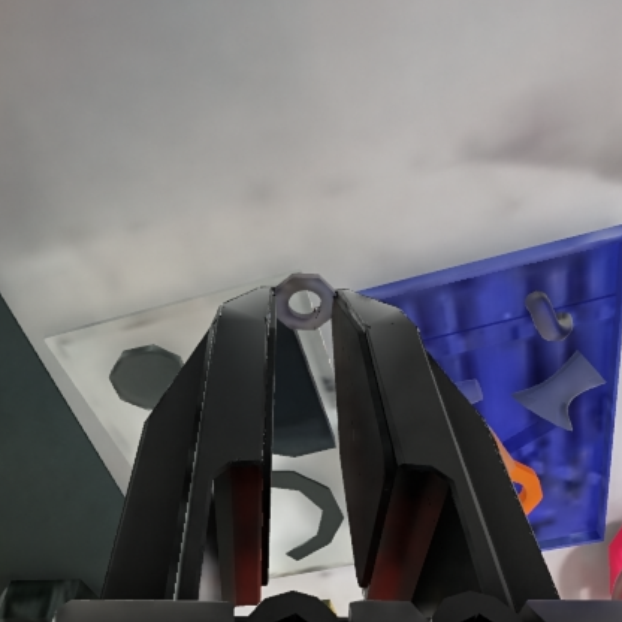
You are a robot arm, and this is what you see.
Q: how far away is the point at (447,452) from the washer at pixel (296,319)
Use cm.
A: Looks like 5.4 cm.
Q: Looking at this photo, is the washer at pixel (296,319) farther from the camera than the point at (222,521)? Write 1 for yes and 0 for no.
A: 1
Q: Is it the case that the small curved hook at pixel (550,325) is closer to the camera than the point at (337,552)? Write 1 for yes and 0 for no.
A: 1
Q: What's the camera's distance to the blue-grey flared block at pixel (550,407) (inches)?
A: I'd say 6.1 in.
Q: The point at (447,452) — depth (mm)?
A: Estimated at 59 mm.
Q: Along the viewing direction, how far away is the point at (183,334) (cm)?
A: I'd estimate 15.1 cm.
